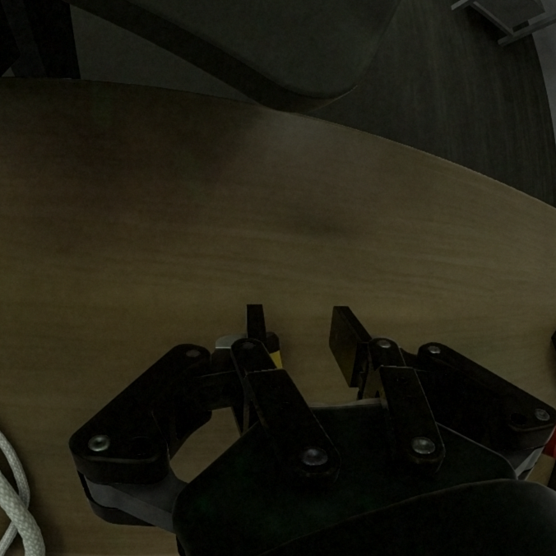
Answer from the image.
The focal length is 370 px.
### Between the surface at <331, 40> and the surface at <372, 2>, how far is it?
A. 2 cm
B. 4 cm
B.

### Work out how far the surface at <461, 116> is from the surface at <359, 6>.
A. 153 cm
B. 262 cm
A.

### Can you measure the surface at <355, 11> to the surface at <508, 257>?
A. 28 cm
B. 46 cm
A.

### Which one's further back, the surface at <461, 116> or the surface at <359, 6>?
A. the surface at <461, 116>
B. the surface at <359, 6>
A.

